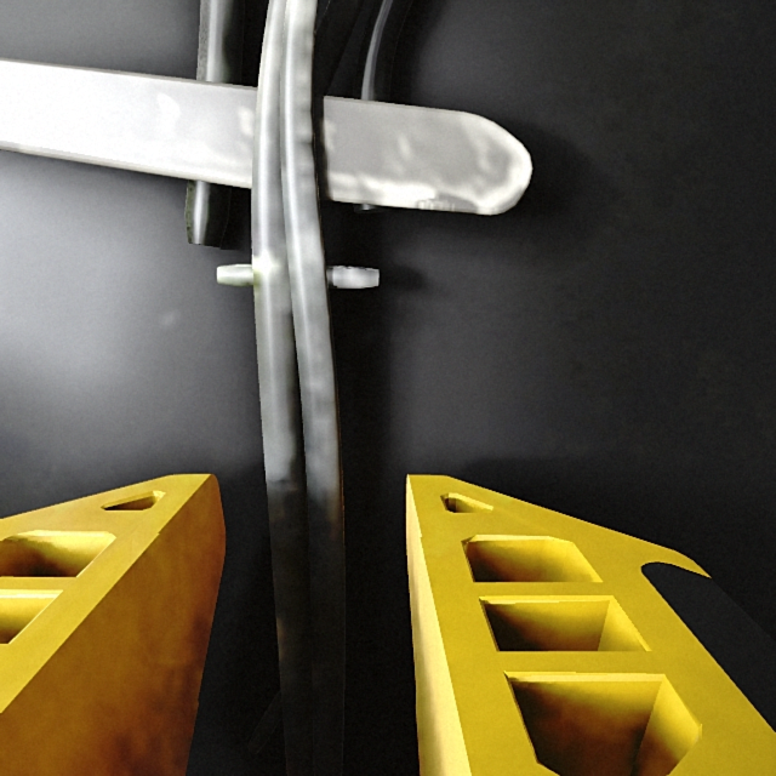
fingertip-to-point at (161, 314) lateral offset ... left: 2 cm
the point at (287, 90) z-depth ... 9 cm
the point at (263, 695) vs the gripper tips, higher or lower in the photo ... lower
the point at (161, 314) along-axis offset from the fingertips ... 2 cm
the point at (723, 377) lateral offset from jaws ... right: 6 cm
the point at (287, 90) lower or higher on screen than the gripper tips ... higher
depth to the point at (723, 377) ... 11 cm
